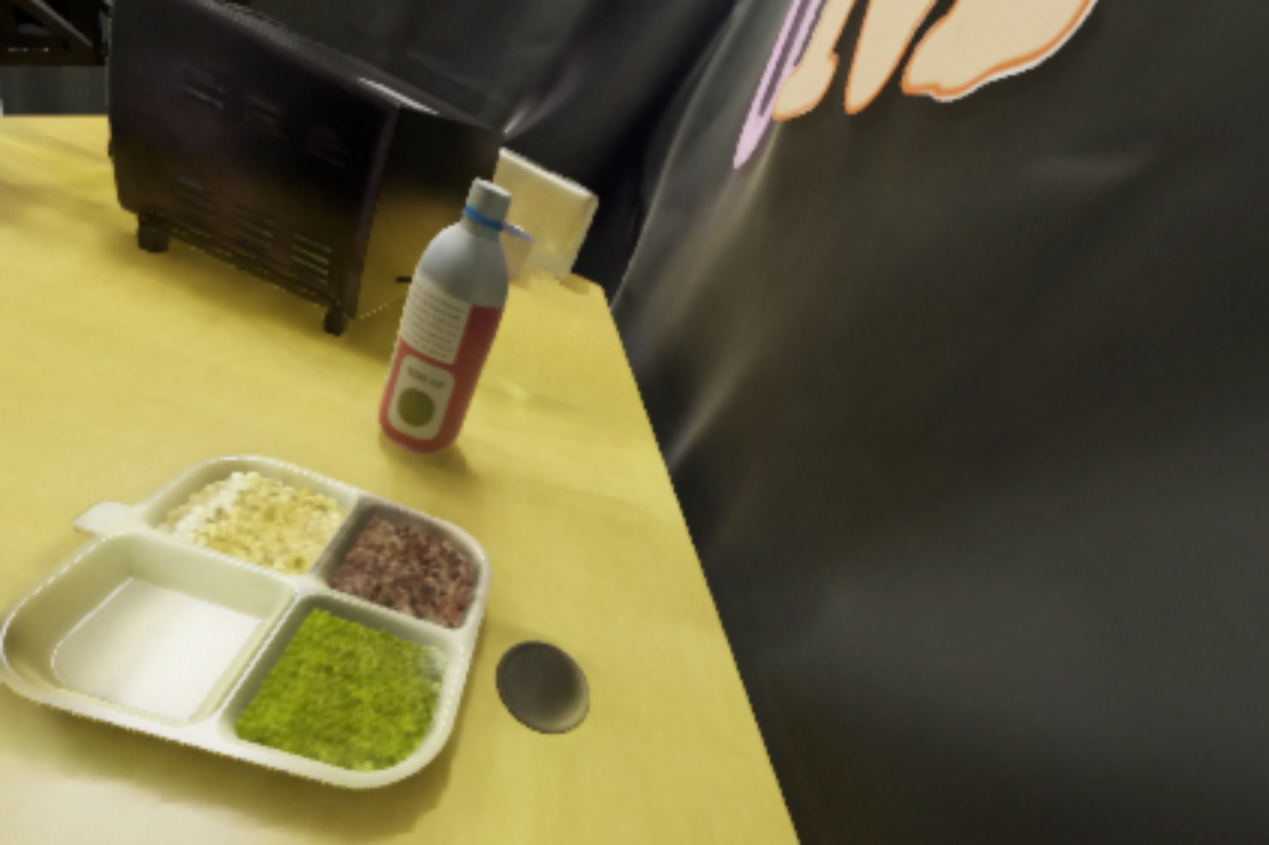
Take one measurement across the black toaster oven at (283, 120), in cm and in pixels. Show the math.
Real size ≈ 23.9 cm
Endpoints: (220, 261), (319, 42)
Apparent size = √((319 − 220)² + (261 − 42)²) = 240 px
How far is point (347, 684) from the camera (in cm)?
23.6
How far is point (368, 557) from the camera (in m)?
0.300
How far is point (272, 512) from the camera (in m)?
0.294
